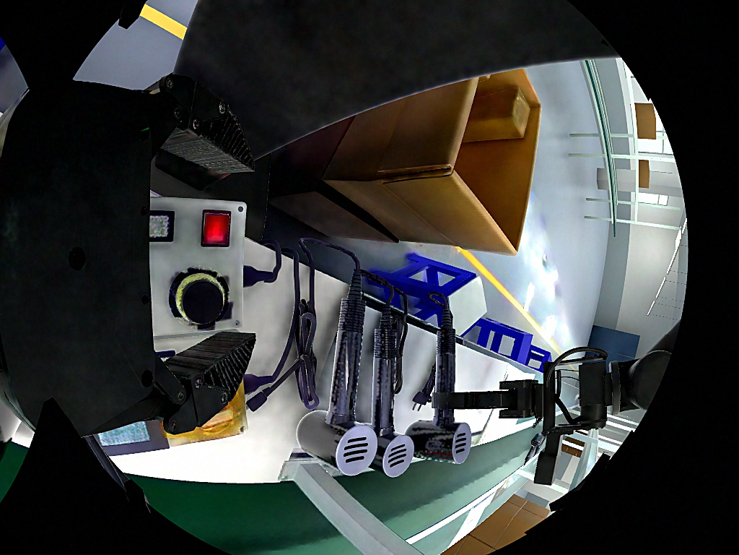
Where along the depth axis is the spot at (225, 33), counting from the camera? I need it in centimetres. That's 13.6 centimetres.
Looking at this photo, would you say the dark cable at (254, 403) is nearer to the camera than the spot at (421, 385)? yes
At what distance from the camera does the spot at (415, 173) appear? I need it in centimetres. About 50.1 centimetres.
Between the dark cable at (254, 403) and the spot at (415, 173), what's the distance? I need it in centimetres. Best guess: 43.0 centimetres.
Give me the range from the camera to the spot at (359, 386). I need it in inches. Its depth is about 18.2 inches.
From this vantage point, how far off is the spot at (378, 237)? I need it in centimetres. 96.2 centimetres, roughly.
